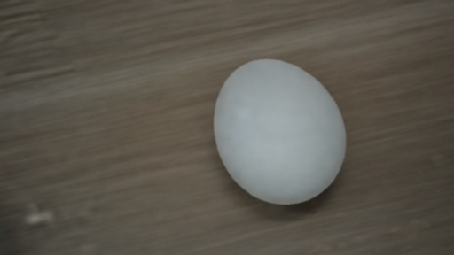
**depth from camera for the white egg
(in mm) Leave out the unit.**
256

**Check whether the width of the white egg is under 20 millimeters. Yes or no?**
no

